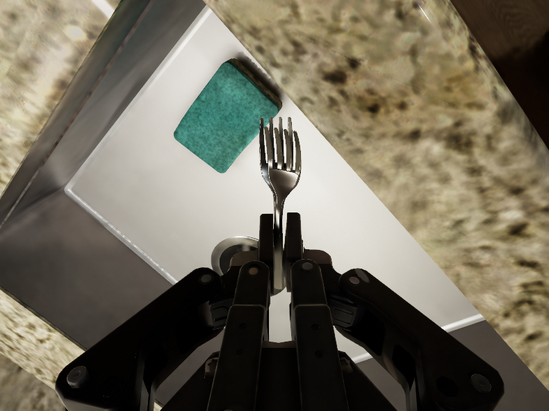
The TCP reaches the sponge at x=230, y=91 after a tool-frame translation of 48 millimeters to the left, 22 millimeters up and 190 millimeters forward.
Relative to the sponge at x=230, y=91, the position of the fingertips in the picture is lower.
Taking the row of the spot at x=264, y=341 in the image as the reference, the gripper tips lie above it.
